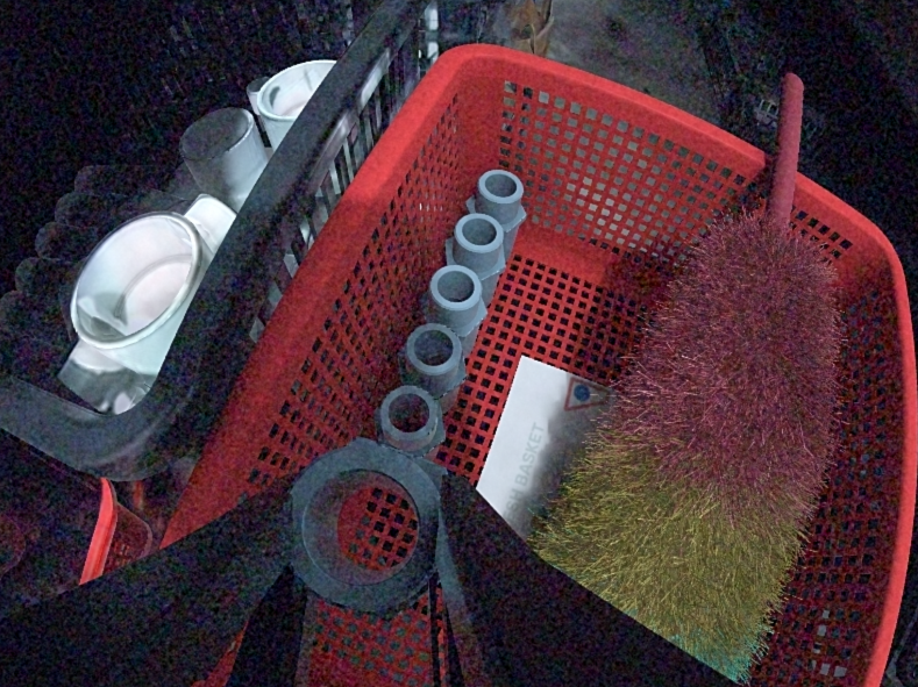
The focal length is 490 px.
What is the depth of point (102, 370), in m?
0.18
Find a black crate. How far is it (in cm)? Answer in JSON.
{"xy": [204, 355], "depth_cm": 12.6}
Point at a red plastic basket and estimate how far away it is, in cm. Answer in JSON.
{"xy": [139, 542], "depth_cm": 32.0}
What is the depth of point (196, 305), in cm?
13.1
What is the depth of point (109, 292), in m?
0.20
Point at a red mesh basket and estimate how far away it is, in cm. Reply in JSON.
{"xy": [529, 456], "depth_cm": 26.0}
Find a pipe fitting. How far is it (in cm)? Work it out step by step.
Pixel: (313, 508)
Opposite edges: (292, 506), (436, 546)
Size in the image = sqrt((436 - 292)^2 + (546 - 506)^2) = 149 px
Real size ≈ 2.2 cm
Distance = focal length * real size / size in the image = 490 * 2.2 / 149 = 7.2 cm
